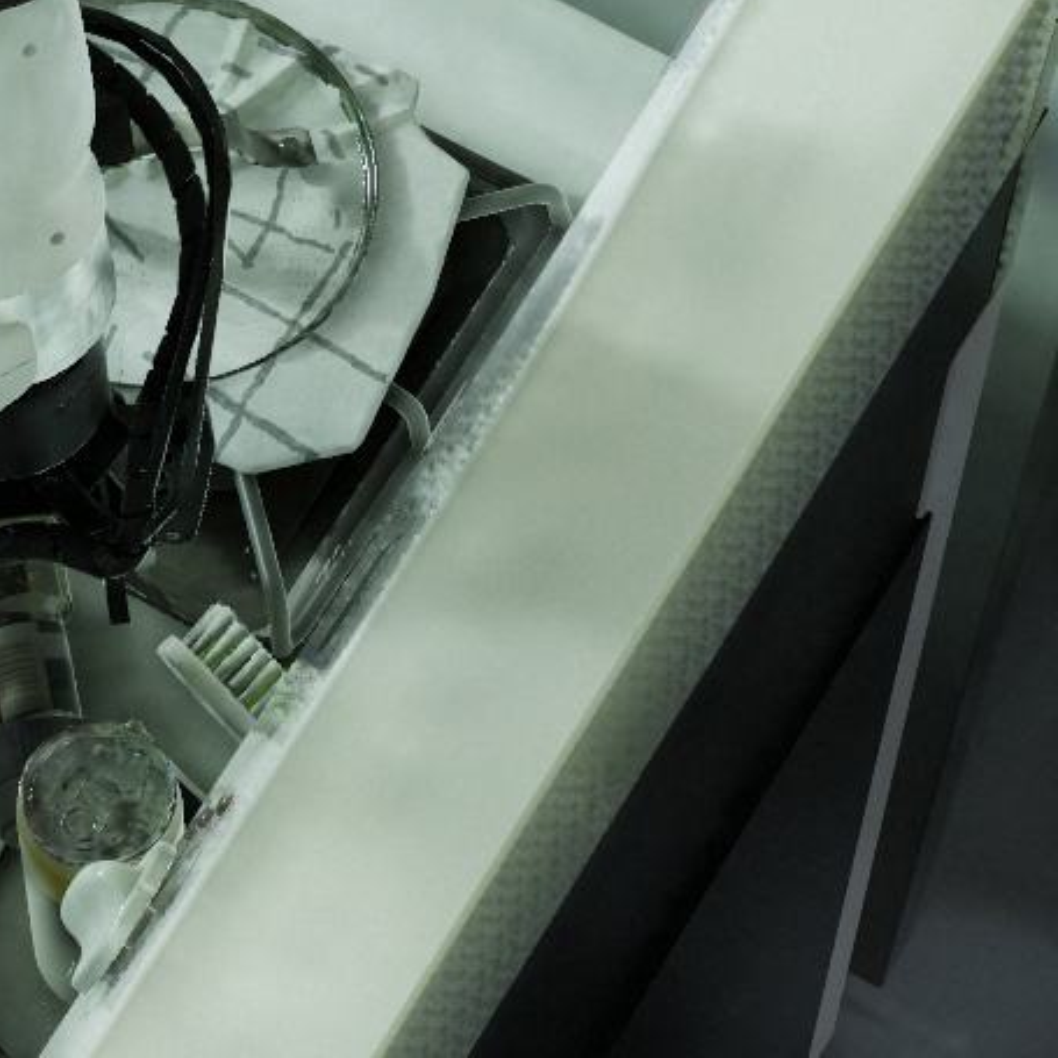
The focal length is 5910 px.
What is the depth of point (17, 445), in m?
1.954
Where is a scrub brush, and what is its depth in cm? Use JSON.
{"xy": [240, 684], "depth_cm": 211.0}
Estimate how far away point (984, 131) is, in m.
1.995
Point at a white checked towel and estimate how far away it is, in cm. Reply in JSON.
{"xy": [287, 415], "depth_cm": 213.7}
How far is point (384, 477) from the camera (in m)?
2.176
